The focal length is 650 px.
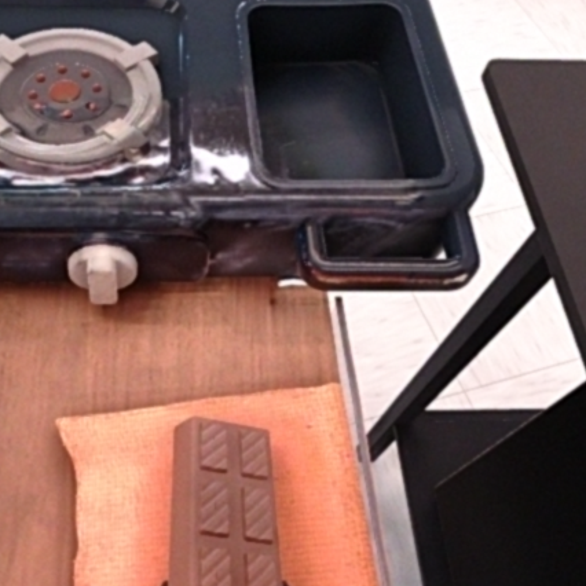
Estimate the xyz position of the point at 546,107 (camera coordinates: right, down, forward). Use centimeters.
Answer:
(13.6, -10.1, 37.5)

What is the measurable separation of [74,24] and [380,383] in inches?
33.79

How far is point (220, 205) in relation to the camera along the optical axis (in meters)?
0.244

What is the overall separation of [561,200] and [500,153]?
3.571 feet

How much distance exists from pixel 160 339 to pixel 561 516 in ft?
1.409

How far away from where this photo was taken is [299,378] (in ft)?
0.865

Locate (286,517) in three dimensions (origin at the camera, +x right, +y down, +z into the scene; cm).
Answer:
(-0.3, 7.6, 22.5)

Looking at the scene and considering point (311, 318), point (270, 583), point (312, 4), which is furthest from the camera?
point (312, 4)

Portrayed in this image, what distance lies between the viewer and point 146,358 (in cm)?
25.6

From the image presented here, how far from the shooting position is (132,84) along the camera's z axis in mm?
267

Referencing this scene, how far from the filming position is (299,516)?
0.743 feet

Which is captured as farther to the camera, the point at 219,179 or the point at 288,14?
the point at 288,14

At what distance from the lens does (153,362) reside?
0.256 m

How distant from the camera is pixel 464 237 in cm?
26.0

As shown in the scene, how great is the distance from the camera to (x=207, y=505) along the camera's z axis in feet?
0.637

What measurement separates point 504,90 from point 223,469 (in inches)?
10.93
